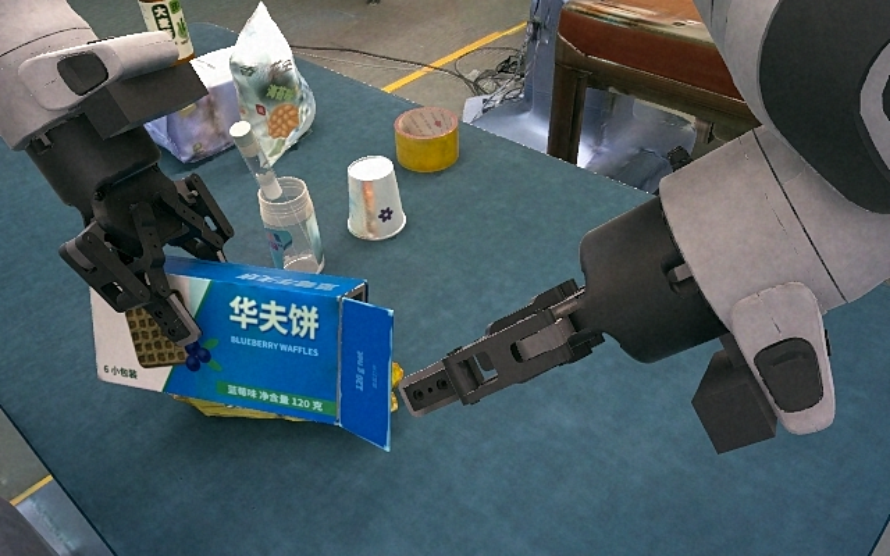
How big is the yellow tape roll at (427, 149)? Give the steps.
Actual size ≈ 8.9 cm
Opposite edges: (394, 139), (458, 139)
Size in pixels = 458 - 394 = 64 px
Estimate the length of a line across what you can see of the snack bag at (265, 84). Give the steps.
Actual size ≈ 17.9 cm
Opposite edges: (240, 34), (295, 142)
Size in pixels = √((295 - 240)² + (142 - 34)²) = 121 px
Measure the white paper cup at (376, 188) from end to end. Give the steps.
Actual size ≈ 10.4 cm
Opposite edges: (376, 156), (376, 240)
Size in pixels = 240 - 156 = 84 px
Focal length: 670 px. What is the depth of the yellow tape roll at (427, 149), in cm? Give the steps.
Depth = focal length × actual size / size in pixels = 670 × 8.9 / 64 = 93.2 cm
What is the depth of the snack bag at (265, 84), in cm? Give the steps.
Depth = focal length × actual size / size in pixels = 670 × 17.9 / 121 = 99.1 cm
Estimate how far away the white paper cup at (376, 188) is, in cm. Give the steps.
Depth = focal length × actual size / size in pixels = 670 × 10.4 / 84 = 83.0 cm
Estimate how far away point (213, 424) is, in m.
0.63
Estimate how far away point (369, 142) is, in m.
1.01
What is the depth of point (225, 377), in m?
0.49
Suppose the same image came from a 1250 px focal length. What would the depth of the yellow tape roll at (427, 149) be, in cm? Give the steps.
Depth = focal length × actual size / size in pixels = 1250 × 8.9 / 64 = 173.8 cm
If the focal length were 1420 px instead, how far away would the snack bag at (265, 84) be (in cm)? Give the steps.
Depth = focal length × actual size / size in pixels = 1420 × 17.9 / 121 = 210.1 cm
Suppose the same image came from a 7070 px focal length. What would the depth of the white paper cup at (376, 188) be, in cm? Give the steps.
Depth = focal length × actual size / size in pixels = 7070 × 10.4 / 84 = 875.3 cm
